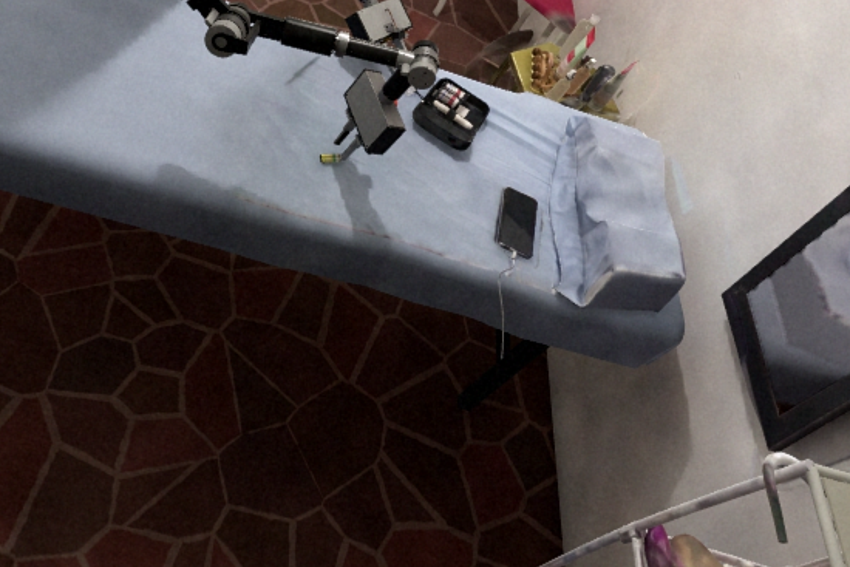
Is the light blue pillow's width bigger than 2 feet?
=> Nope
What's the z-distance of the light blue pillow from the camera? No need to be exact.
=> 5 feet
